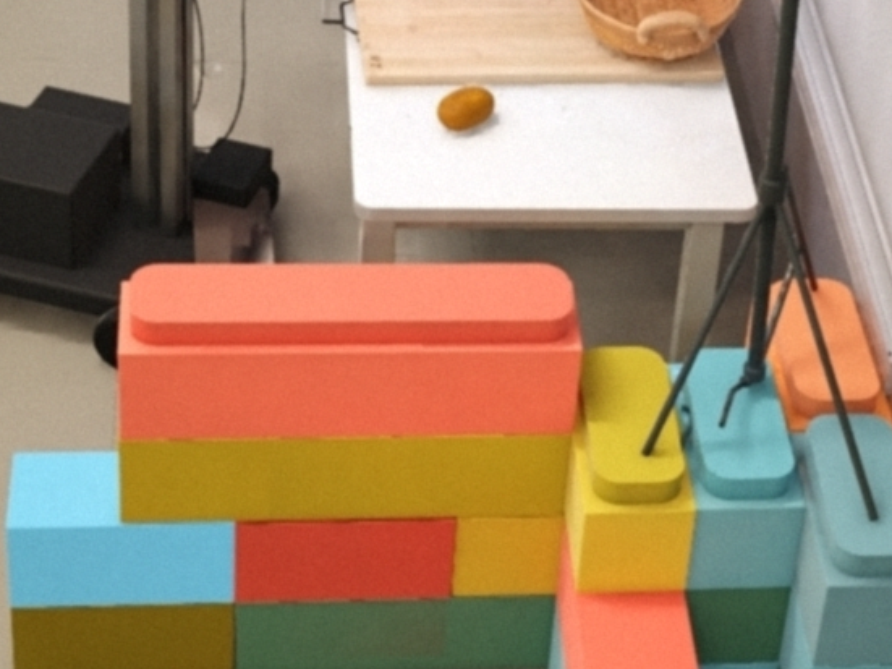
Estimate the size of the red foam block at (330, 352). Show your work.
Actual span ≈ 60.6 cm
Edges: (118, 352), (582, 352)
Span in the image = 582 − 118 = 464 px
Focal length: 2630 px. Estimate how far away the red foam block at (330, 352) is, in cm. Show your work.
Depth = focal length × actual span / span in the image = 2630 × 60.6 / 464 = 343.5 cm
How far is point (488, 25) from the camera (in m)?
4.229
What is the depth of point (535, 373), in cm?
354.2
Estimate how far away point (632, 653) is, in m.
3.502
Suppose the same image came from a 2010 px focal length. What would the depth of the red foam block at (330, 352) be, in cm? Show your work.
Depth = focal length × actual span / span in the image = 2010 × 60.6 / 464 = 262.5 cm
